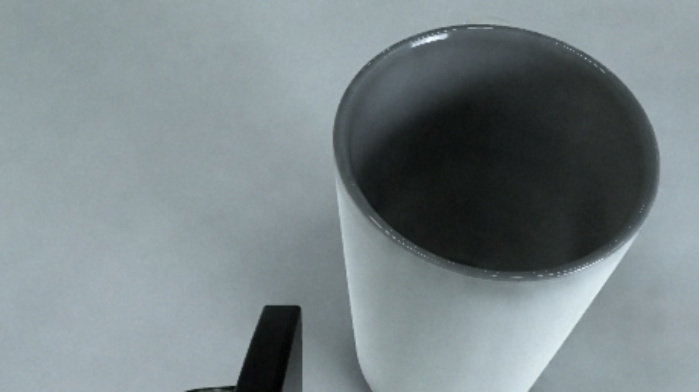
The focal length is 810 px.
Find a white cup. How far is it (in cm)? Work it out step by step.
Pixel: (470, 145)
Edges: (357, 356), (572, 45)
Apparent size = √((572 − 357)² + (356 − 45)²) = 378 px
Physical size ≈ 12.1 cm
Depth = focal length × physical size / apparent size = 810 × 12.1 / 378 = 25.9 cm
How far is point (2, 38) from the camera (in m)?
0.393
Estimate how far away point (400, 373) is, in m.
0.252
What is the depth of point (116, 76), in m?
0.383
